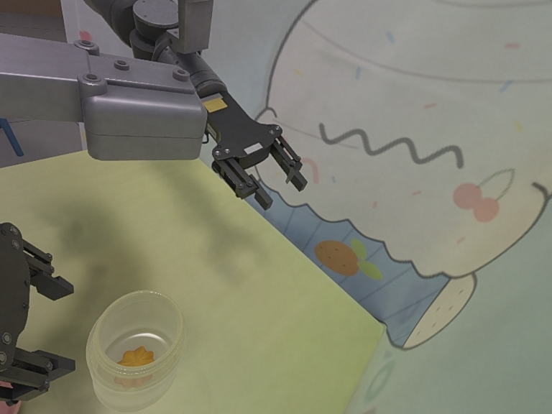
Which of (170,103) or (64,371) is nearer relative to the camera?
(170,103)

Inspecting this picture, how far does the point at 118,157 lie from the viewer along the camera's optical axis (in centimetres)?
10.7

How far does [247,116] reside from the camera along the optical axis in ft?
1.05

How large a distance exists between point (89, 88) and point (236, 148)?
8.14 inches

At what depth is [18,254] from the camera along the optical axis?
17.3cm

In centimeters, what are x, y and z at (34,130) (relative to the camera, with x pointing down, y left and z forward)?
(-40.8, 128.9, 148.5)

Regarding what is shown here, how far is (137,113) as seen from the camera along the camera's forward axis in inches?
3.87

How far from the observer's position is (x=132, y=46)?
0.35 metres

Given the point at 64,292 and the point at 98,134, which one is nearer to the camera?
the point at 98,134

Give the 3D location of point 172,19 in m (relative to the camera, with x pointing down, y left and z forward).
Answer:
(-0.226, 0.125, 0.337)

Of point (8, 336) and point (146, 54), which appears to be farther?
point (146, 54)

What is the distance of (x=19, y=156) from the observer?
1.34 m

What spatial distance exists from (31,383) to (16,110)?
5.98 inches

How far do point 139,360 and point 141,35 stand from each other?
1.278 feet

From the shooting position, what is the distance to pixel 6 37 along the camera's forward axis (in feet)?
0.31

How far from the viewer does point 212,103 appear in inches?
12.47

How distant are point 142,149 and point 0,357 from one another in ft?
0.41
